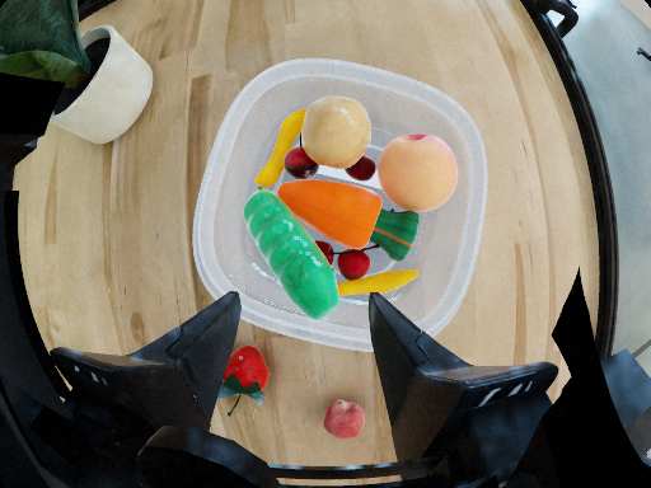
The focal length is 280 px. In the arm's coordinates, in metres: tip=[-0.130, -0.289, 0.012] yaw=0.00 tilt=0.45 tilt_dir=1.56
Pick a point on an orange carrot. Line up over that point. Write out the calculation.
Orange carrot: pixel (355, 220)
Where the gripper would land: (306, 295)
Gap right in the image ≈ 0.027 m
Gap up in the image ≈ 0.039 m
Image right, in the arm's axes = (cos(yaw), sin(yaw)) = (cos(0.00), sin(0.00)) = (1.000, 0.000)
Image up, in the arm's axes = (-sin(yaw), cos(yaw)) = (0.000, 1.000)
Move = gap right * image right + gap up * image up = 0.027 * (1.000, 0.000) + 0.039 * (0.000, 1.000) = (0.027, 0.039) m
New position = tip + move = (-0.130, -0.289) + (0.027, 0.039) = (-0.103, -0.250) m
Distance to move = sqrt(0.027^2 + 0.039^2) = 0.047 m
Lined up to begin with (within 0.02 m)? 0.047 >= 0.02, so no
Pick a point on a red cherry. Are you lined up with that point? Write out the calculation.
Red cherry: pixel (346, 270)
Where the gripper would land: (306, 295)
Gap right in the image ≈ 0.023 m
Gap up in the image ≈ 0.009 m
Image right, in the arm's axes = (cos(yaw), sin(yaw)) = (cos(0.00), sin(0.00)) = (1.000, 0.000)
Image up, in the arm's axes = (-sin(yaw), cos(yaw)) = (0.000, 1.000)
Move = gap right * image right + gap up * image up = 0.023 * (1.000, 0.000) + 0.009 * (0.000, 1.000) = (0.023, 0.009) m
New position = tip + move = (-0.130, -0.289) + (0.023, 0.009) = (-0.107, -0.280) m
Distance to move = sqrt(0.023^2 + 0.009^2) = 0.025 m
Lined up (within 0.02 m)? 0.025 >= 0.02, so no
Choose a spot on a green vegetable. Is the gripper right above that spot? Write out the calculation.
Green vegetable: pixel (286, 238)
Where the gripper would land: (306, 295)
Gap right in the image ≈ -0.011 m
Gap up in the image ≈ 0.029 m
Image right, in the arm's axes = (cos(yaw), sin(yaw)) = (cos(0.00), sin(0.00)) = (1.000, 0.000)
Image up, in the arm's axes = (-sin(yaw), cos(yaw)) = (0.000, 1.000)
Move = gap right * image right + gap up * image up = -0.011 * (1.000, 0.000) + 0.029 * (0.000, 1.000) = (-0.011, 0.029) m
New position = tip + move = (-0.130, -0.289) + (-0.011, 0.029) = (-0.141, -0.260) m
Distance to move = sqrt((-0.011)^2 + 0.029^2) = 0.031 m
Lined up (within 0.02 m)? 0.031 >= 0.02, so no
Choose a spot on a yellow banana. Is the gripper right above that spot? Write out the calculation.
Yellow banana: pixel (369, 282)
Where the gripper would land: (306, 295)
Gap right in the image ≈ 0.039 m
Gap up in the image ≈ 0.000 m
Image right, in the arm's axes = (cos(yaw), sin(yaw)) = (cos(0.00), sin(0.00)) = (1.000, 0.000)
Image up, in the arm's axes = (-sin(yaw), cos(yaw)) = (0.000, 1.000)
Move = gap right * image right + gap up * image up = 0.039 * (1.000, 0.000) + 0.000 * (0.000, 1.000) = (0.039, 0.000) m
New position = tip + move = (-0.130, -0.289) + (0.039, 0.000) = (-0.091, -0.289) m
Distance to move = sqrt(0.039^2 + 0.000^2) = 0.039 m
Lined up (within 0.02 m)? 0.039 >= 0.02, so no
